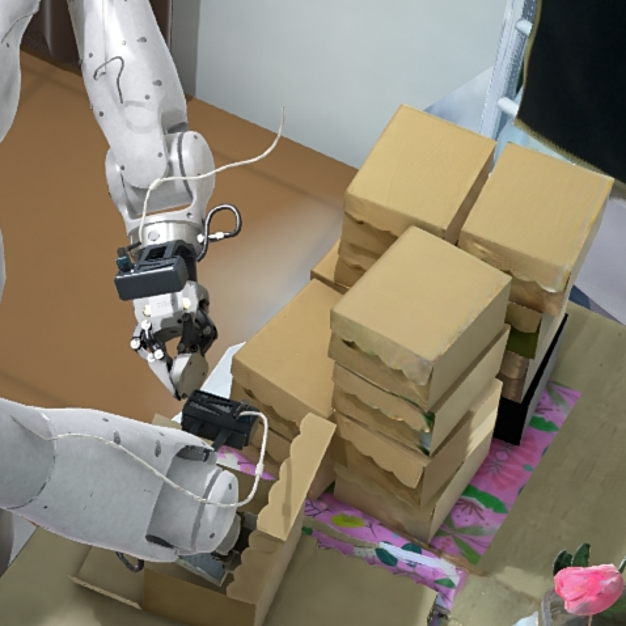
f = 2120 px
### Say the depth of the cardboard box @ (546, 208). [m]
2.09 m

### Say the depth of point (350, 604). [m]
2.07 m

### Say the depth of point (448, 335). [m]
1.96 m

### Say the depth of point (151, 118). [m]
2.18 m

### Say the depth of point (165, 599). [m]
2.02 m

